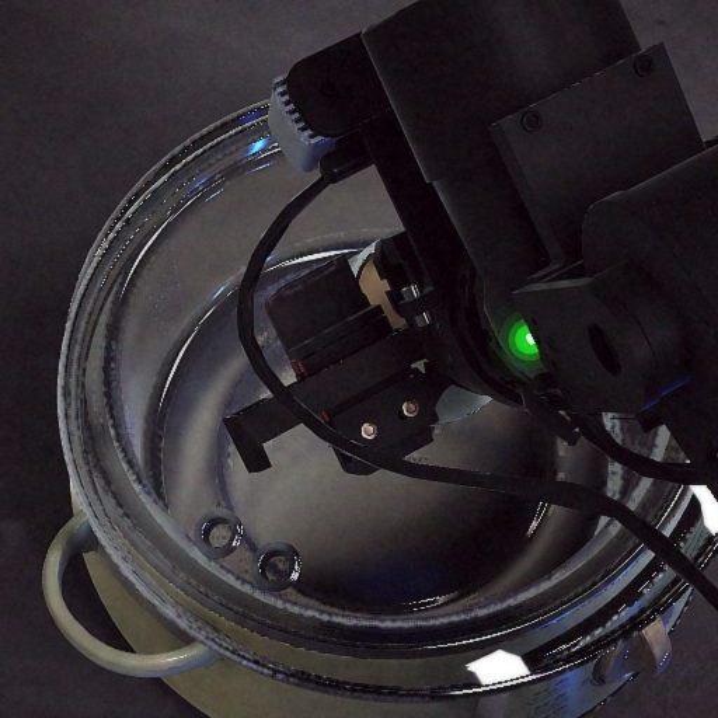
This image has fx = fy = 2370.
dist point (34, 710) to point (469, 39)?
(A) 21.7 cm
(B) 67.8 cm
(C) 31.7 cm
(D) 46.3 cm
D
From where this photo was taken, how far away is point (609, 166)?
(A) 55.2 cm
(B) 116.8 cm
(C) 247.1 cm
A
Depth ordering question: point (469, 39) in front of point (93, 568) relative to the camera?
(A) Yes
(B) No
A
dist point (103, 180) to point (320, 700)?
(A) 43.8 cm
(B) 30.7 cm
B
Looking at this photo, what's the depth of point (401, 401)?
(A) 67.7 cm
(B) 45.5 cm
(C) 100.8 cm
A
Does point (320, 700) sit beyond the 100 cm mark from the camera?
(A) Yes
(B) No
B
